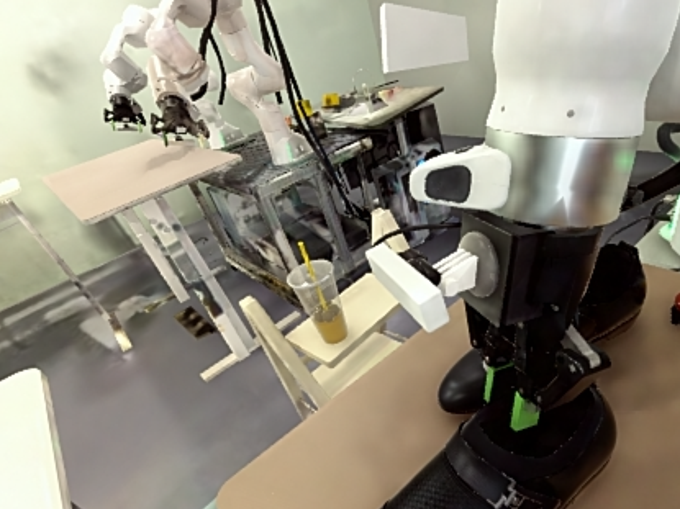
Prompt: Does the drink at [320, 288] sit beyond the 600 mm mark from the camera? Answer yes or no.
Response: Yes.

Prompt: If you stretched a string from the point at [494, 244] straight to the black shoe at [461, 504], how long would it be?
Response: About 190 mm.

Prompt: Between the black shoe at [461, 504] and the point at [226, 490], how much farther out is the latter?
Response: About 162 mm.

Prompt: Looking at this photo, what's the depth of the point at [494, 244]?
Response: About 240 mm.

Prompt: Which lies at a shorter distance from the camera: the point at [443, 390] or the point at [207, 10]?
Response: The point at [443, 390].

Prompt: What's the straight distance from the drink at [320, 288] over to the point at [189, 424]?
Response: About 1315 mm.

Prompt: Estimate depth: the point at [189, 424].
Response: About 1807 mm.

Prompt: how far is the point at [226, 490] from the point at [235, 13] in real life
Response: About 1692 mm.

